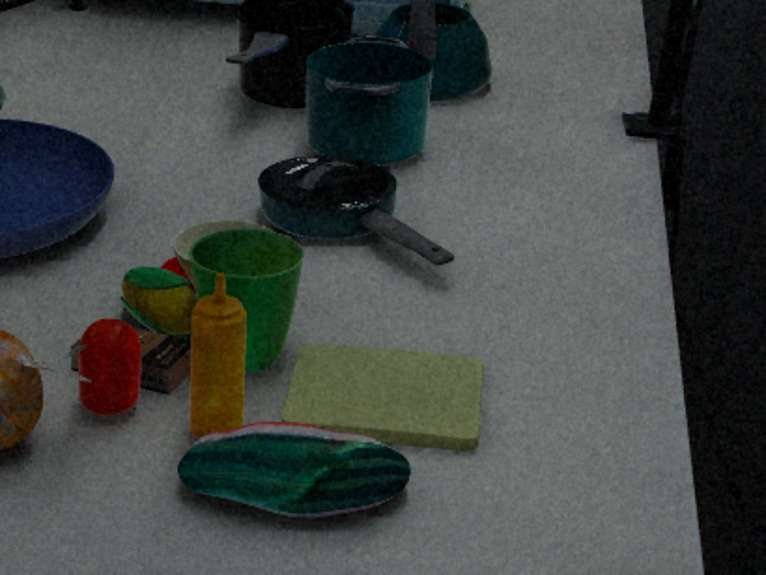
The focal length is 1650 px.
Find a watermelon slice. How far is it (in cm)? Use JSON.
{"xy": [340, 473], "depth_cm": 96.3}
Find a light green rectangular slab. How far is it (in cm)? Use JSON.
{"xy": [408, 396], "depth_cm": 109.4}
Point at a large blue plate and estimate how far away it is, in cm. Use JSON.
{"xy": [66, 191], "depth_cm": 141.2}
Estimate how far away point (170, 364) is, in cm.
111.3
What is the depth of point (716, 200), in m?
2.551
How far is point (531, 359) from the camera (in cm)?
115.7
